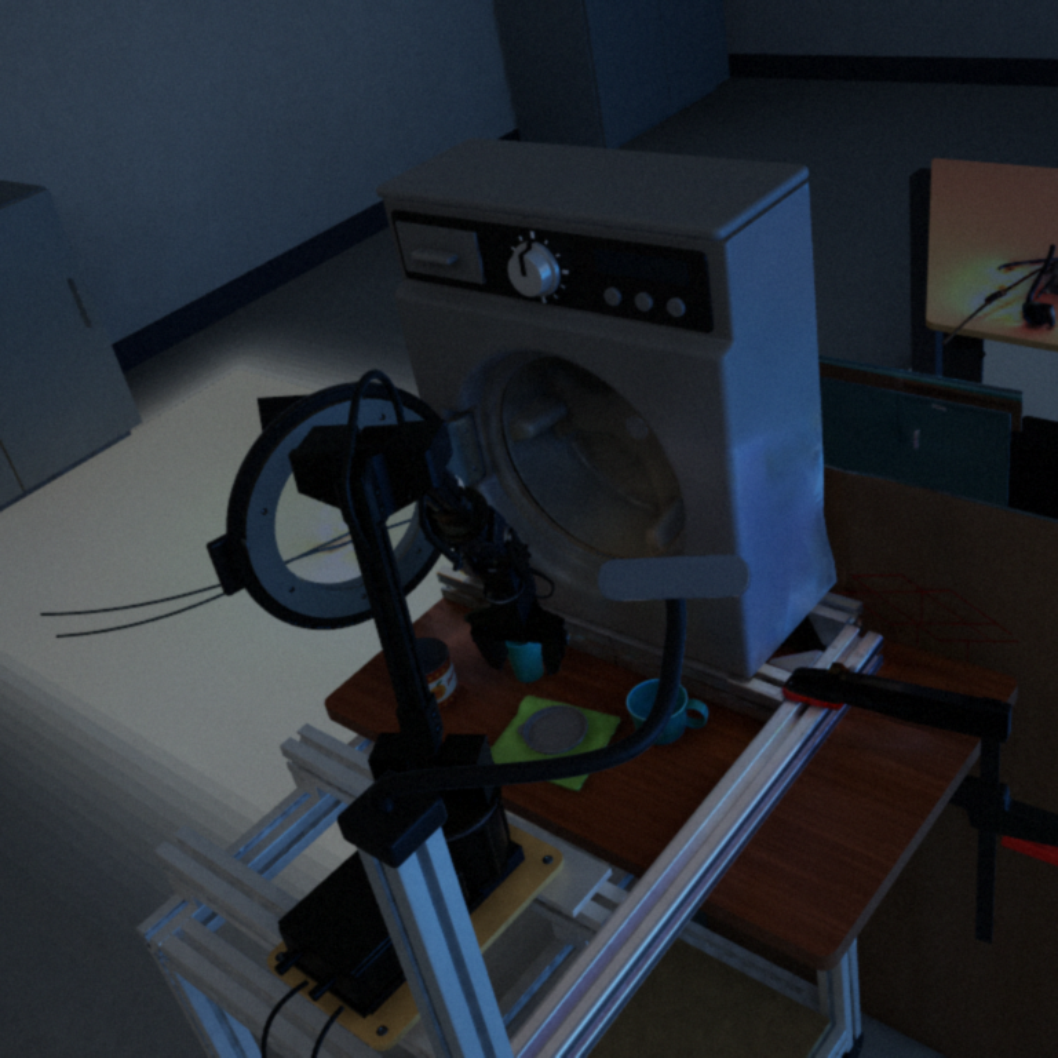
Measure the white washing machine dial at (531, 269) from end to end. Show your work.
True span: about 4.8 cm
Edges: (513, 251), (553, 291)
Apparent span = sqrt((553 - 513)^2 + (291 - 251)^2) = 57 px
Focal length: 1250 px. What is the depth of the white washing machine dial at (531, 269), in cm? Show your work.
Distance = focal length * true span / apparent span = 1250 * 4.8 / 57 = 105.3 cm
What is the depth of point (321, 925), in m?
0.94
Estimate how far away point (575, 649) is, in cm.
133.1
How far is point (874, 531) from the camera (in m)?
1.25
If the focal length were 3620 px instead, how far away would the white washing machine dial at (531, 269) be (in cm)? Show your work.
Distance = focal length * true span / apparent span = 3620 * 4.8 / 57 = 304.8 cm
